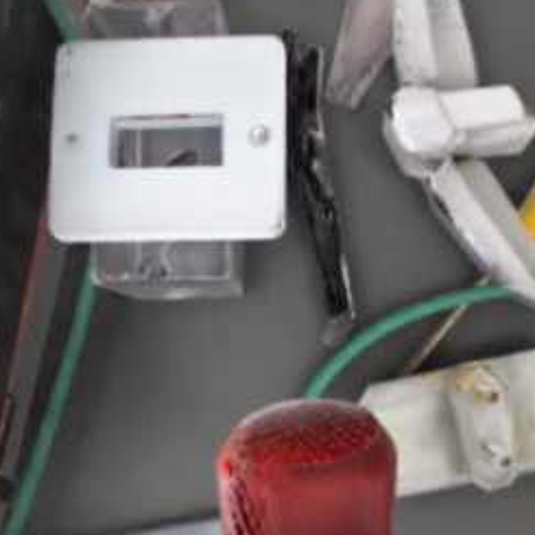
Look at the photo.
Depth of the cream plug adapter from the viewer in centimeters?
About 21.5 cm

Would the white switch cover plate go between two walls 10 cm apart? Return a boolean.
True

